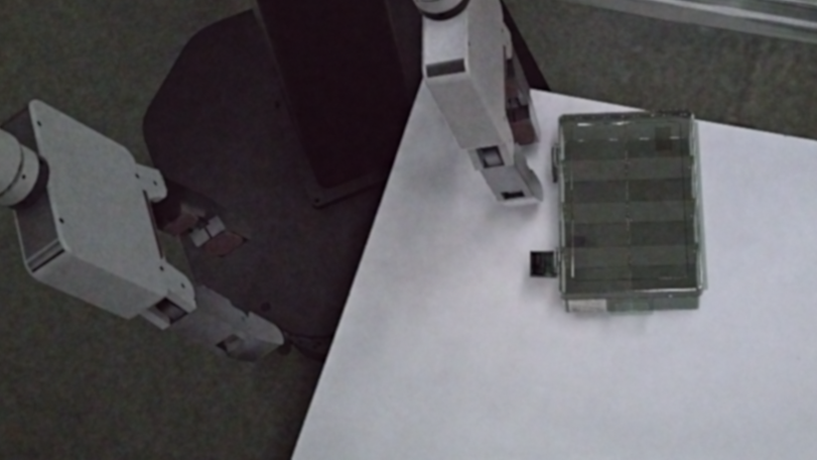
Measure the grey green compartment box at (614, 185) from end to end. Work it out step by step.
Actual size ~ 20.2 cm
Endpoints: (612, 112), (620, 315)
Size in pixels = sqrt((620 - 612)**2 + (315 - 112)**2) = 203 px
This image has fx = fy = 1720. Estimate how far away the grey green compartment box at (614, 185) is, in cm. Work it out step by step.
Distance from the camera = focal length * actual size / size in pixels = 1720 * 20.2 / 203 = 171.2 cm
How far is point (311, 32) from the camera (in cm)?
193.8
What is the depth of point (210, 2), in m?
2.734
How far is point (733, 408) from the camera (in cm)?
154.9
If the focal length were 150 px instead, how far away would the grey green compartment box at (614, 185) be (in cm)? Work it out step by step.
Distance from the camera = focal length * actual size / size in pixels = 150 * 20.2 / 203 = 14.9 cm
